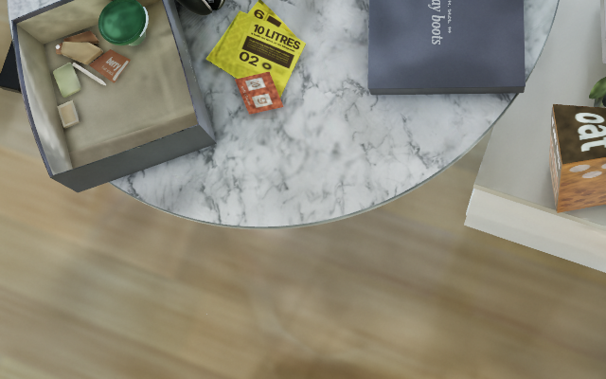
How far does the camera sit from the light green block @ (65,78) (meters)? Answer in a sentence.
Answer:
Seen from the camera, the light green block @ (65,78) lies at a depth of 1.48 meters.
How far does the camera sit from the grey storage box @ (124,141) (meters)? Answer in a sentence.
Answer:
Seen from the camera, the grey storage box @ (124,141) lies at a depth of 1.45 meters.
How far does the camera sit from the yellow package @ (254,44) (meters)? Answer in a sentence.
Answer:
Seen from the camera, the yellow package @ (254,44) lies at a depth of 1.45 meters.
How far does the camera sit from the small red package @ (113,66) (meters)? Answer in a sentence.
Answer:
Seen from the camera, the small red package @ (113,66) lies at a depth of 1.48 meters.
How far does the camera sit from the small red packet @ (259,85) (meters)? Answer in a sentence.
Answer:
Seen from the camera, the small red packet @ (259,85) lies at a depth of 1.43 meters.
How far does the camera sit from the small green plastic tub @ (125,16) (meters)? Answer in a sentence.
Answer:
Seen from the camera, the small green plastic tub @ (125,16) lies at a depth of 1.43 meters.
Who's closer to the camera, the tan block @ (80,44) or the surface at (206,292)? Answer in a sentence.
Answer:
Between the tan block @ (80,44) and the surface at (206,292), the one more in the foreground is the tan block @ (80,44).
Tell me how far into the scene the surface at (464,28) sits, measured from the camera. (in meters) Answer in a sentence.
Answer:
As far as I can tell, the surface at (464,28) is 1.37 meters from the camera.
